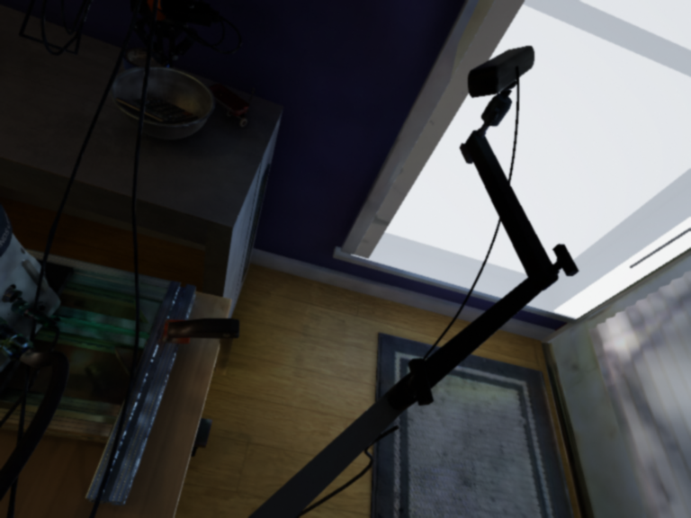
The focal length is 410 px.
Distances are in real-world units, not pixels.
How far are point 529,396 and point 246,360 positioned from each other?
1.154 m

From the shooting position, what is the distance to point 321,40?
3.212 ft

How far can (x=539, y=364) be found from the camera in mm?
1822

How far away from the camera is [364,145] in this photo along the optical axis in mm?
1195

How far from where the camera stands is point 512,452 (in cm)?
152.7

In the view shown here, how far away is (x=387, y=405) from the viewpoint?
35.1cm

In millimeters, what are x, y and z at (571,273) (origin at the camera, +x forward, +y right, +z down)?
(424, 233, 15)

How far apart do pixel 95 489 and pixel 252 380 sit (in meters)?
0.953

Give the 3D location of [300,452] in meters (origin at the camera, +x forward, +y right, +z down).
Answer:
(1.309, -0.142, 0.617)

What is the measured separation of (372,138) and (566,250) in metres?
0.827

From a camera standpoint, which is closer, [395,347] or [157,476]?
[157,476]

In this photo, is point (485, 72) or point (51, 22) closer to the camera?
point (485, 72)

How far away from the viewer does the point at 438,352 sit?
0.368 meters

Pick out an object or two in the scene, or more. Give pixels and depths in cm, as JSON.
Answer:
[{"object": "red toy wagon", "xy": [239, 104], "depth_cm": 98.3}]

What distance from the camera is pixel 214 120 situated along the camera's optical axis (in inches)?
37.95

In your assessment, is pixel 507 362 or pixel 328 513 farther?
pixel 507 362

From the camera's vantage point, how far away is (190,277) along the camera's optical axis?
1.548 m

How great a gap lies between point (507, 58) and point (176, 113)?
678 millimetres
